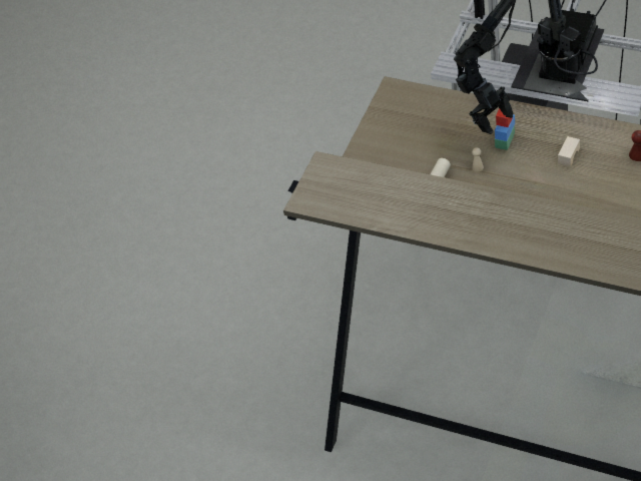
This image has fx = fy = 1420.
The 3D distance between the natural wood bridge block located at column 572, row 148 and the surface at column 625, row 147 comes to 0.4 ft.
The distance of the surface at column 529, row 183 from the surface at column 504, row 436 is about 2.2 ft.
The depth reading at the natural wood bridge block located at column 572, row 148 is 10.3 ft.
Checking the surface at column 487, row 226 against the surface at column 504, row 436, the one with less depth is the surface at column 487, row 226.
